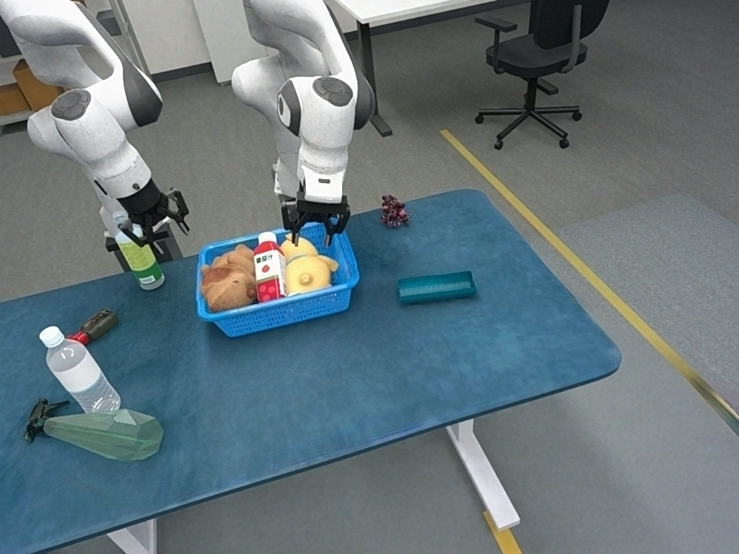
The small dark bottle @ (105, 317) or the green spray bottle @ (116, 443): which one is nearer the camera? Reply in plain English. -> The green spray bottle is closer to the camera.
Taking depth into account, what's the distance between the clear water bottle @ (75, 365) and the red bottle @ (270, 270)? Round it. Reply in plain English. -> About 41 cm.
Depth of the teal trough @ (434, 285) from the viewer? Round it. Reply in plain English. -> It's 121 cm away.
